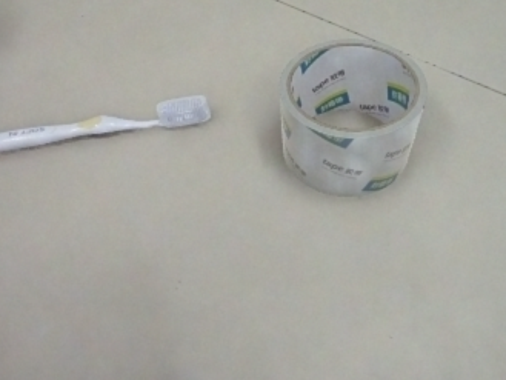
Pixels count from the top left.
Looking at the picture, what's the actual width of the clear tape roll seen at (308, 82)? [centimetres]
8.2 cm
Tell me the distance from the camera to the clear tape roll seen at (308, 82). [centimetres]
29.0 cm
